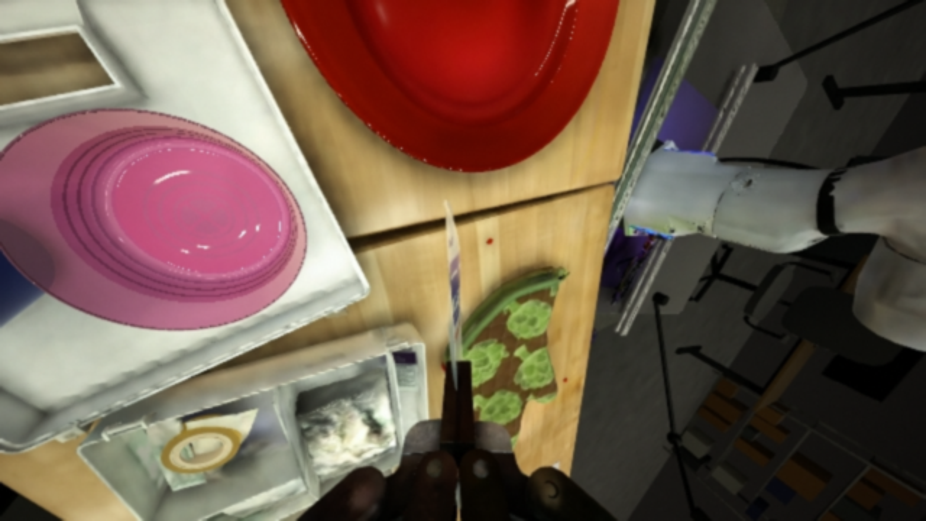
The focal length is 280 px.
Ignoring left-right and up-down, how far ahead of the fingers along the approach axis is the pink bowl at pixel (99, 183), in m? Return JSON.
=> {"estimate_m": 0.068}
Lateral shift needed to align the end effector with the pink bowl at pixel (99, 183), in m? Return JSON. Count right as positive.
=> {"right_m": -0.204}
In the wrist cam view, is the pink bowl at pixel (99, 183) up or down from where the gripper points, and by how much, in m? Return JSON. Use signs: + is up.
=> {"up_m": 0.075}
